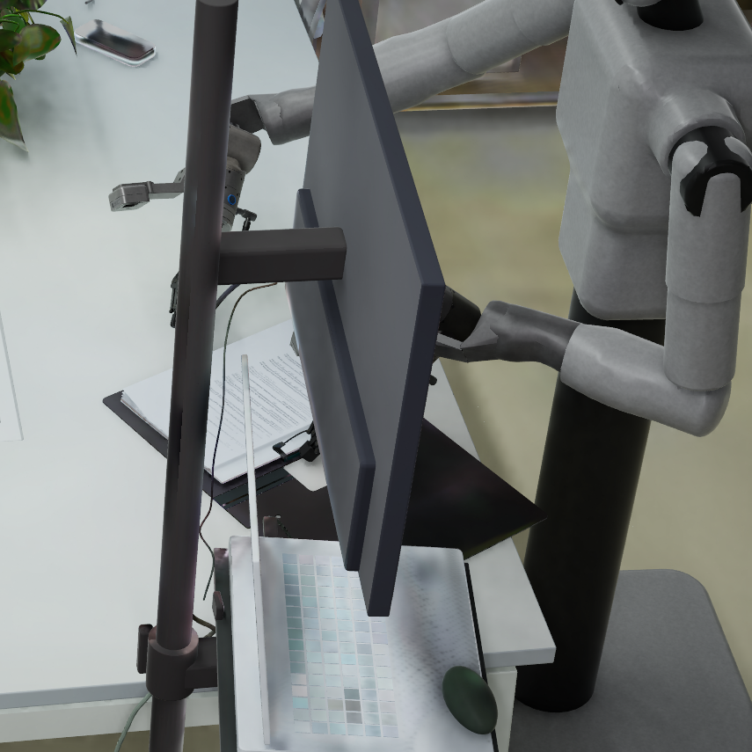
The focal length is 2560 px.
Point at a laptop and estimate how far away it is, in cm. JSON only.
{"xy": [338, 675], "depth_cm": 272.2}
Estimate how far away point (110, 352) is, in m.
3.369
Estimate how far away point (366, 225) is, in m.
2.384
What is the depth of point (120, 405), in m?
3.279
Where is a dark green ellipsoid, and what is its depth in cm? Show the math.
Position in the image: (464, 695)
Edge pixels: (450, 712), (489, 688)
Size in pixels = √((489 − 450)² + (712 − 688)²) = 46 px
Actual size ≈ 4.9 cm
Depth = focal length × actual size / size in pixels = 2560 × 4.9 / 46 = 272.7 cm
